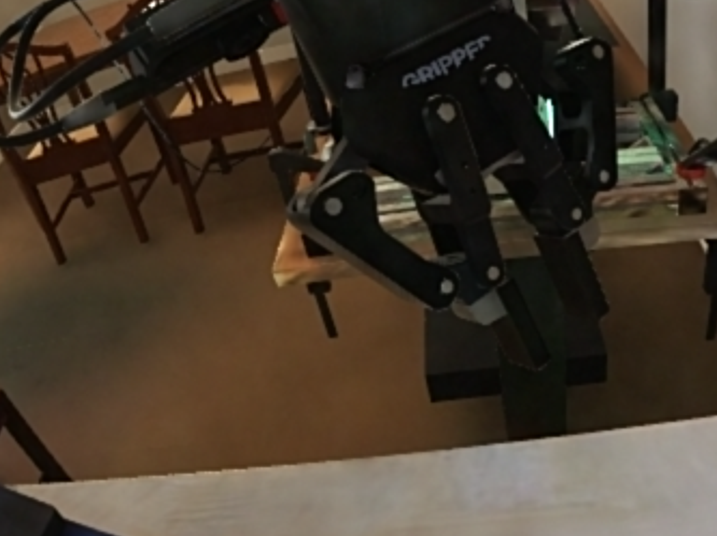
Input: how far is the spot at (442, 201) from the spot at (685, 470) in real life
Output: about 0.130m
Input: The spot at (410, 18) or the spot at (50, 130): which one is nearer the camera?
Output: the spot at (410, 18)
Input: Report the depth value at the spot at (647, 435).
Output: about 0.245m
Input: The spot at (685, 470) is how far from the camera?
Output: about 0.228m
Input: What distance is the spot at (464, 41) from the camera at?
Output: about 0.230m
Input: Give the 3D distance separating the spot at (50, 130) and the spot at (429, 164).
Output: about 0.151m
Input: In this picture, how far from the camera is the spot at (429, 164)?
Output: about 0.231m
